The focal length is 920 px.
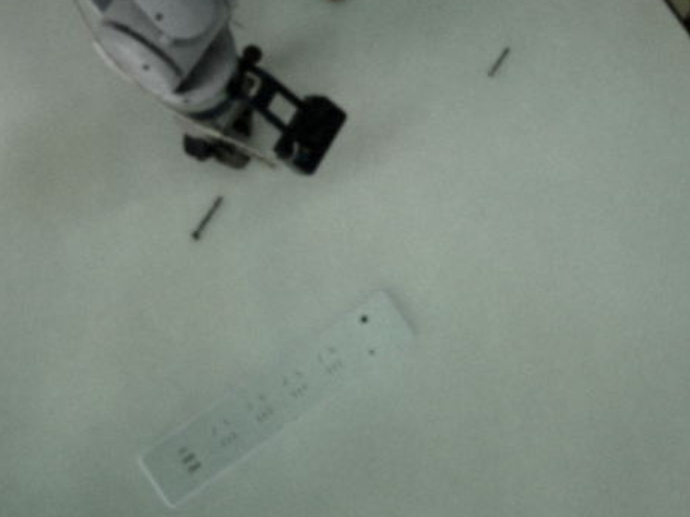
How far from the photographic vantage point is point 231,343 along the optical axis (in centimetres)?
92.9

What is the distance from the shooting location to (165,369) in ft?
3.01

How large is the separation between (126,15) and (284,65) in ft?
1.06

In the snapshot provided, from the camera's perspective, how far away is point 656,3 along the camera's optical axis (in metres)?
1.04

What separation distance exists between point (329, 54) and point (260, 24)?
0.260ft

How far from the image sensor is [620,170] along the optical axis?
3.297 ft

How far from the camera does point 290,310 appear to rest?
0.94 metres

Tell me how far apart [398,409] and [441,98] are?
335mm

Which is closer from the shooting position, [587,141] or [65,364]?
[65,364]

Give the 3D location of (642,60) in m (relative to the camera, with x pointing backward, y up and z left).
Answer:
(-1.025, 0.221, -0.333)

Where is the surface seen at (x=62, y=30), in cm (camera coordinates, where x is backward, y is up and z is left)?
(-95.0, 23.5, 29.1)

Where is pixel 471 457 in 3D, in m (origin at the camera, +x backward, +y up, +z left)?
(-0.943, -0.204, -0.130)

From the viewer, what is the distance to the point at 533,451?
3.123ft

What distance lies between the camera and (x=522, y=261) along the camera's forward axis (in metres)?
0.98

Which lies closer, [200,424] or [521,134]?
[200,424]

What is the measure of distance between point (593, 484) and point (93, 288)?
1.801ft

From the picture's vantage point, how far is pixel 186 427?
0.91 m

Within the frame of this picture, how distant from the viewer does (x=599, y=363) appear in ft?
3.19

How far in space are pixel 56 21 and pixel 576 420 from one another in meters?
0.68

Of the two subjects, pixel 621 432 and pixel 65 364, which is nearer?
pixel 65 364

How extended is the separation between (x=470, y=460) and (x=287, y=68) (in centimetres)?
45.2
